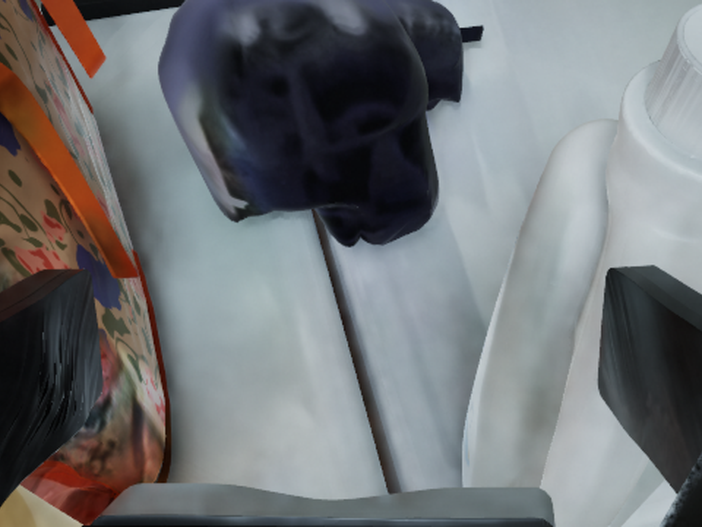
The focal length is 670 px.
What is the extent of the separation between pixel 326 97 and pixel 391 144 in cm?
5.6

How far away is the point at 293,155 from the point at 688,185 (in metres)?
0.269

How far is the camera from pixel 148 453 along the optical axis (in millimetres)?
409

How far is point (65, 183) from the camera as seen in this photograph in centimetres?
40.2

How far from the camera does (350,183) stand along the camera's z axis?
0.460m

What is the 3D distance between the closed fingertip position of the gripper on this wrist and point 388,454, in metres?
0.388

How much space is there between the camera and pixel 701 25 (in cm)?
19.9

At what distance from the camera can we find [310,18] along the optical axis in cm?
42.2

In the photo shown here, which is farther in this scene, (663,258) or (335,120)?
(335,120)

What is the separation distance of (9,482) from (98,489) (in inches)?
13.60

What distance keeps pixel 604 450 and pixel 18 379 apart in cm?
19.6

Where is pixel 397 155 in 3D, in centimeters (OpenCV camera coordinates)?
(3.1, -7.3, 45.3)

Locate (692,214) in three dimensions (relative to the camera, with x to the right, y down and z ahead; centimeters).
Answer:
(10.9, -1.6, 21.2)

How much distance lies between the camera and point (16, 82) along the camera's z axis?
1.303ft

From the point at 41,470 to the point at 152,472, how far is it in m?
0.076

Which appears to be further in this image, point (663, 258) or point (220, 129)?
point (220, 129)

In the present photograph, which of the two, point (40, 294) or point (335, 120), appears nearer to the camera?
point (40, 294)

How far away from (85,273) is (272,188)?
1.137ft

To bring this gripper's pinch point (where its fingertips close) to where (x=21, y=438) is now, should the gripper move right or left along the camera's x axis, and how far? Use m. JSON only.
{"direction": "left", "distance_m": 0.041}

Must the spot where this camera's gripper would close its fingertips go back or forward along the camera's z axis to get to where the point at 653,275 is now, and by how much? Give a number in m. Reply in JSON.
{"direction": "back", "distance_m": 0.023}

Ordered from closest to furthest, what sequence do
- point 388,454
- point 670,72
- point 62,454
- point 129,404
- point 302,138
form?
point 670,72 < point 62,454 < point 129,404 < point 302,138 < point 388,454

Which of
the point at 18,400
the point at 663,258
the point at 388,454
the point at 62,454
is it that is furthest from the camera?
the point at 388,454

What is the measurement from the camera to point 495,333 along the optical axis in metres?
0.300

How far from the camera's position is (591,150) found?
0.270 m

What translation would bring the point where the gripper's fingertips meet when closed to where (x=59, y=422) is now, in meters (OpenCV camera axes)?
(-0.040, 0.014, -0.028)

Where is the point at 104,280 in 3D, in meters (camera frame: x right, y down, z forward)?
(-0.152, 0.010, 0.420)

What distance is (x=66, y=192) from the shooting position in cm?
39.9
